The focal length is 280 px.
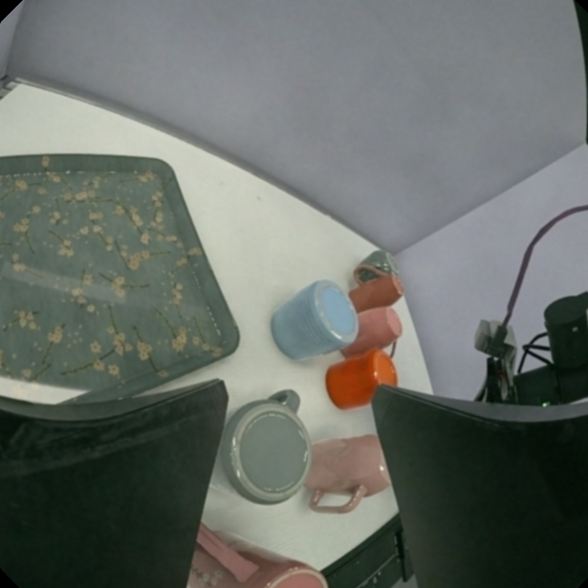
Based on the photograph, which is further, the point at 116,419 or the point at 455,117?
the point at 455,117

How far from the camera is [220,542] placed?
0.478 feet

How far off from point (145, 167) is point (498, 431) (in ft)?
1.467

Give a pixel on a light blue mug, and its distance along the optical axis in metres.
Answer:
(324, 317), 0.338 metres

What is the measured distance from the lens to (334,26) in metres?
0.301

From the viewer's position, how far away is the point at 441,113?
1.511 feet

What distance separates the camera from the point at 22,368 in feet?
0.506

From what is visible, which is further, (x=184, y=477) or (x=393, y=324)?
(x=393, y=324)

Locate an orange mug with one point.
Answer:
(367, 368)

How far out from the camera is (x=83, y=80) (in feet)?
0.927

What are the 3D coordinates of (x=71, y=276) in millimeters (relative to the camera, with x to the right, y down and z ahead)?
(-228, -18, 223)

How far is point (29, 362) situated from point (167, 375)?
140mm

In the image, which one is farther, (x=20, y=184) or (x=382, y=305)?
(x=382, y=305)

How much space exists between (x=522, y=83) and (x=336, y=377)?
0.766 metres

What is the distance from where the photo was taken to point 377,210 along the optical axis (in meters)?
0.749

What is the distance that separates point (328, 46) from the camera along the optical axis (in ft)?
1.101

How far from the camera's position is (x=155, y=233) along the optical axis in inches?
12.65

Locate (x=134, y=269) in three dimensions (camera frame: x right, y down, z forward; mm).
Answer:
(-182, -28, 282)

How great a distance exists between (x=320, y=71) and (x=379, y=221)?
49.6 centimetres

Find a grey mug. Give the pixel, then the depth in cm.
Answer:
[264,476], 19.6 cm
